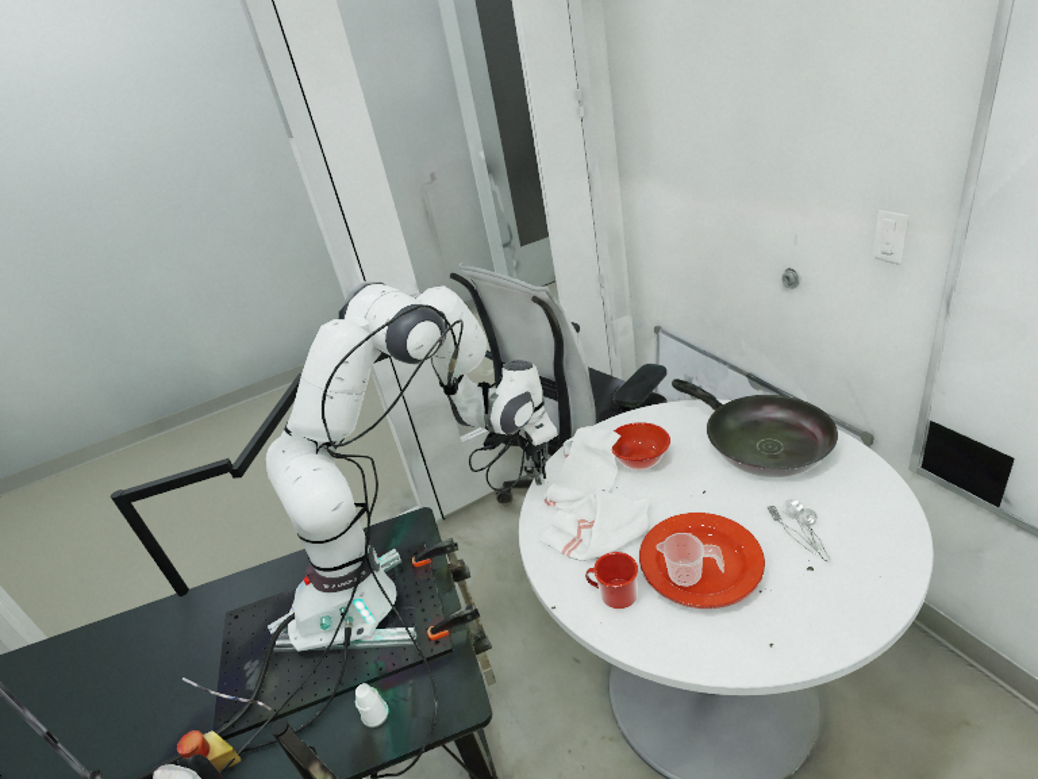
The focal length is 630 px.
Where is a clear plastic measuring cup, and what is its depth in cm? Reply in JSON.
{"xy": [691, 552], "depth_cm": 134.9}
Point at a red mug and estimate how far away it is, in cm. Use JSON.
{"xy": [614, 579], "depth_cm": 137.8}
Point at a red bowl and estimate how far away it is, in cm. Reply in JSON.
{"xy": [637, 438], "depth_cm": 174.7}
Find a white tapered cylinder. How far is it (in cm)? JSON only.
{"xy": [368, 697], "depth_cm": 109.8}
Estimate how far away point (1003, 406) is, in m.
1.454
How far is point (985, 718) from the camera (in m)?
1.695
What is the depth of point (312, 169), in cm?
192.4
